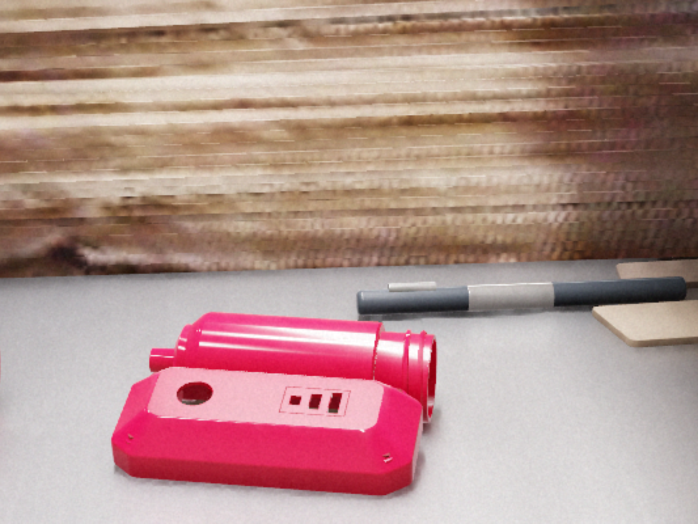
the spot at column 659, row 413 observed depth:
618 mm
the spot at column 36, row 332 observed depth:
680 mm
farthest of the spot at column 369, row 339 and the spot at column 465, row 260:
The spot at column 465, row 260
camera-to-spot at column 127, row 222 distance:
727 mm
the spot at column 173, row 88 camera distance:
713 mm
